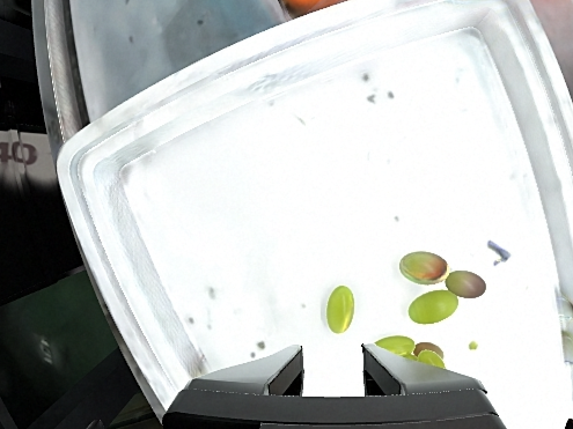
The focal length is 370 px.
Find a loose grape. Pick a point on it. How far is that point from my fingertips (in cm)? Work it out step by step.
Where the fingertips would meet: at (333, 357), depth: about 14.7 cm
Loose grape: at (340, 297), depth: about 21.4 cm
Forward = object depth - fingertip depth = 21.4 - 14.7 = 6.7 cm
Right of the fingertips: about 0.5 cm
Down from the fingertips: about -1.3 cm
Total distance = sqrt(forward^2 + right^2 + down^2) = sqrt(6.7^2 + 0.5^2 + (-1.3)^2) = 6.8 cm
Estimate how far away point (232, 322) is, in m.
0.231
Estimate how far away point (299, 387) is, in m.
0.131
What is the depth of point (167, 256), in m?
0.224
